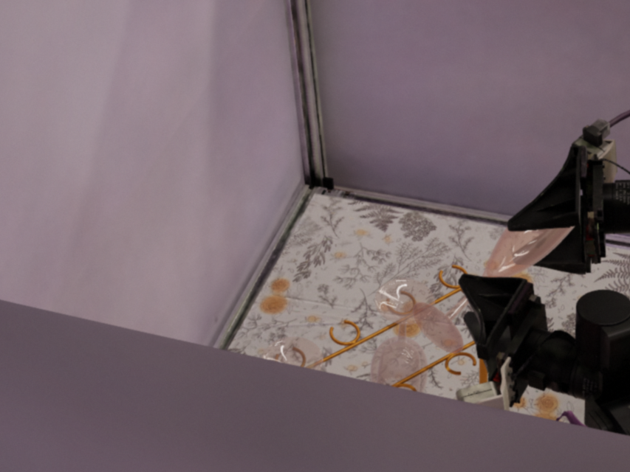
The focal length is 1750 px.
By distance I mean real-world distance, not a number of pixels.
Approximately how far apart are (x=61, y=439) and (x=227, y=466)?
13.8 cm

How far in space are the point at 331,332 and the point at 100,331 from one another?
2.683 feet

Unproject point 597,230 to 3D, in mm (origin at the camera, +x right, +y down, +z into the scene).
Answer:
(305, -6, 1890)

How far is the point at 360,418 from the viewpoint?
116.6cm

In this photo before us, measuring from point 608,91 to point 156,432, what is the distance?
1.391 metres

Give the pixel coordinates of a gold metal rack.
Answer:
(399,383)

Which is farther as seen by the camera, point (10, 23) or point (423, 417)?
point (10, 23)

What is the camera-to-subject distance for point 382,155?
107.80 inches

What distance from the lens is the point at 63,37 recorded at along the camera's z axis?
194.1 centimetres

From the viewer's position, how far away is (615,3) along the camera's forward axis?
2393mm

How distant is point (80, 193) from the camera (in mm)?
2049

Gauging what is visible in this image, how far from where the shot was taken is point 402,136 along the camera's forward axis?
2696 millimetres

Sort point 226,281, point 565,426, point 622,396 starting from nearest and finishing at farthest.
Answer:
point 565,426 < point 622,396 < point 226,281

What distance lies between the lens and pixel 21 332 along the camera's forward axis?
1.239 meters

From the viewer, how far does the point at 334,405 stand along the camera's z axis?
116.7 cm

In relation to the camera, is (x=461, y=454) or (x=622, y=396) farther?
(x=622, y=396)

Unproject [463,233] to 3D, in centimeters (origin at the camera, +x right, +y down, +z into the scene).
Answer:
(22.2, -0.4, 262.5)

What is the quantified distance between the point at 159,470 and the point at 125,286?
0.934 metres
